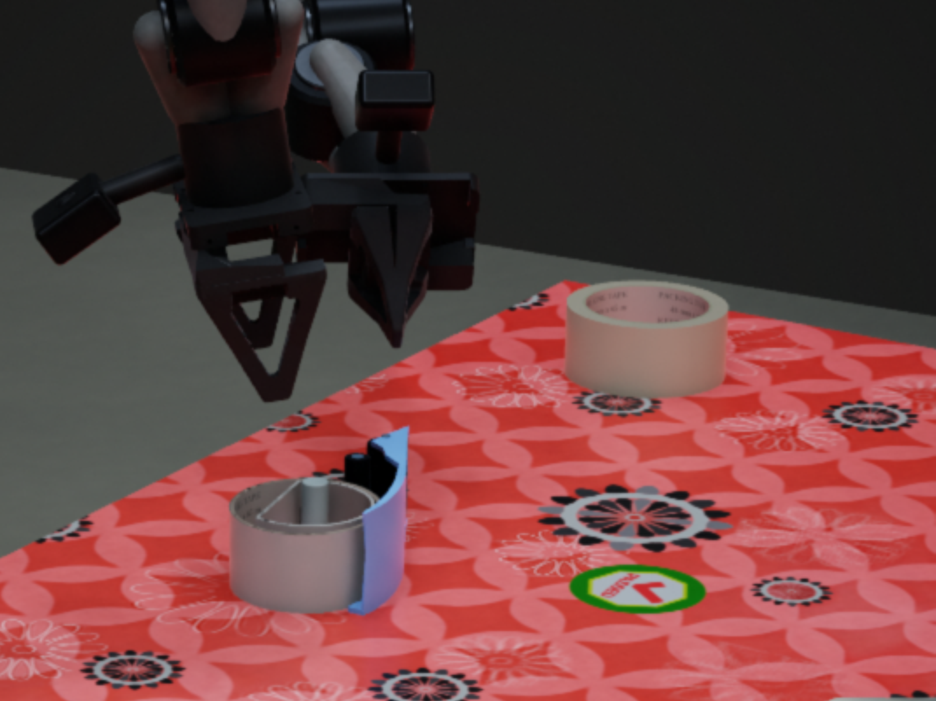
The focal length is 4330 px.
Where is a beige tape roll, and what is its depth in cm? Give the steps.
Position in the image: (677, 353)
Endpoints: (565, 340), (727, 340)
Apparent span = 727 - 565 = 162 px
Physical span ≈ 10.1 cm
Depth = focal length · physical span / apparent span = 4330 · 10.1 / 162 = 270.0 cm
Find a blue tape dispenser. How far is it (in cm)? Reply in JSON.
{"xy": [384, 537], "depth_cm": 231.0}
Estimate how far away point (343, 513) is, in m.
2.36
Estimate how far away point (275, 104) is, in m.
2.24
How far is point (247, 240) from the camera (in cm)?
232.6
